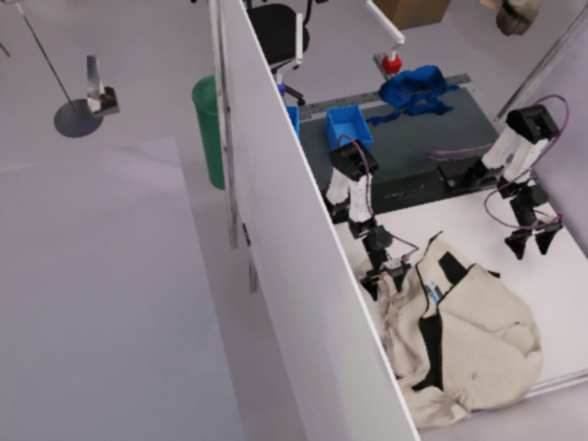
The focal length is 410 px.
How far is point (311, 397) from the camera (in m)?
1.027
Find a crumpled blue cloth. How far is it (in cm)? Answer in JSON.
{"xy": [396, 93], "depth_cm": 183.1}
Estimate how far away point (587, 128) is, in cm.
143.7
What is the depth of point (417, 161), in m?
1.722
